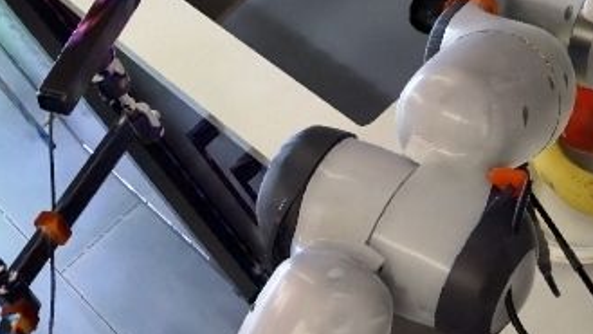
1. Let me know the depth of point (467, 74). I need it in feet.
5.5 feet.
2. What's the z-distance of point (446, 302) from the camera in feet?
5.3 feet.
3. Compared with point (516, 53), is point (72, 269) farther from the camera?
Yes.
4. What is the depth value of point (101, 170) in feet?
7.5 feet.
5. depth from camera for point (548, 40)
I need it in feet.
5.8 feet.
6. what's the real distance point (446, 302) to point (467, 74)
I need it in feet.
0.6 feet.
